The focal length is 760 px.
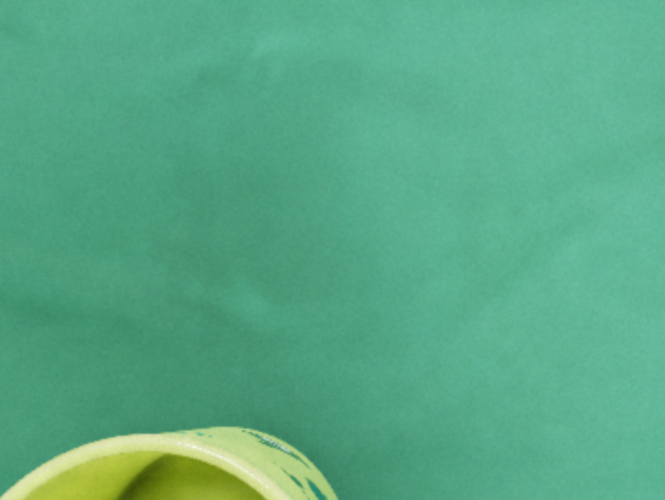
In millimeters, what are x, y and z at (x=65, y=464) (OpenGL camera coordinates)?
(-56, -45, -165)

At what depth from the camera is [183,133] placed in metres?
0.311

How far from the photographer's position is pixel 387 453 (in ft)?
0.921

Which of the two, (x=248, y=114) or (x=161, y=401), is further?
(x=248, y=114)

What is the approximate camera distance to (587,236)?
29.3 centimetres

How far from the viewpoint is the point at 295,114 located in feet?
1.024

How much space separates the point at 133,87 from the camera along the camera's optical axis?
0.314 metres

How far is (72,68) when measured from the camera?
1.038 feet

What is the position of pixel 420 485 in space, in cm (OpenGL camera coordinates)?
(3.2, -8.6, -27.9)

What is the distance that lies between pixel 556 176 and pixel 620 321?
0.202 feet

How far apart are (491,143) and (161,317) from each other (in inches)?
5.83

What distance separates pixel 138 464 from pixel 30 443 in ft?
0.253

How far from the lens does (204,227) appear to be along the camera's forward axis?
30.4cm

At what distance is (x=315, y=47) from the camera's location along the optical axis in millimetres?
317

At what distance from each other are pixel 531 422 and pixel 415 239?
0.082m

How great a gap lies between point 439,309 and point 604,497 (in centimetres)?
9.0

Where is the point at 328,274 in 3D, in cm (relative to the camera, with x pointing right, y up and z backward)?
(-0.1, -0.9, -29.8)

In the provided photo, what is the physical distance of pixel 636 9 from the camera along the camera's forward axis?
1.034 feet

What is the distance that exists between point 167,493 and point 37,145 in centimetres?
15.2
